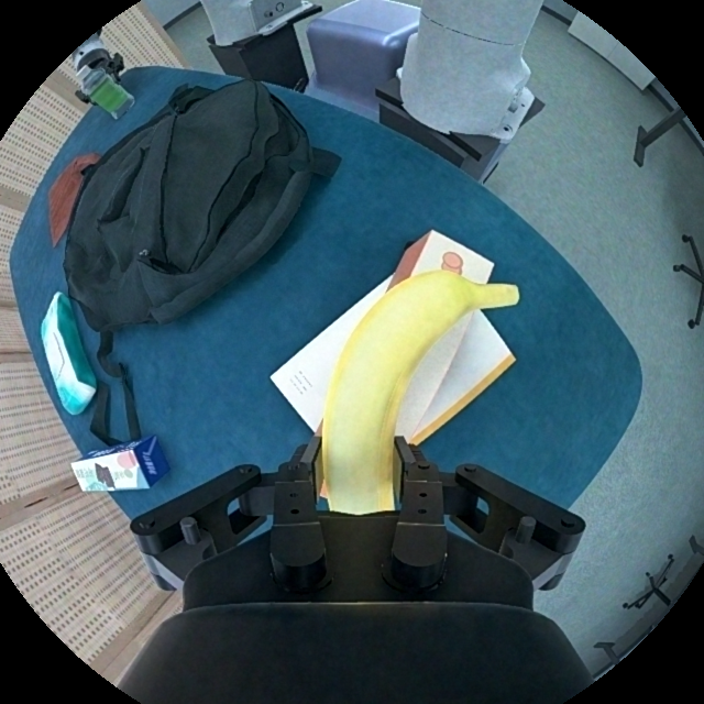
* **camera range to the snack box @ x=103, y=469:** 10.3 inches.
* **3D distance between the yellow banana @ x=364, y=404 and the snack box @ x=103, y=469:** 15.9 inches.
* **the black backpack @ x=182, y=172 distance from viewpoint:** 9.6 inches.
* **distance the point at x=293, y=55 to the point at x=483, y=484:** 31.2 inches.
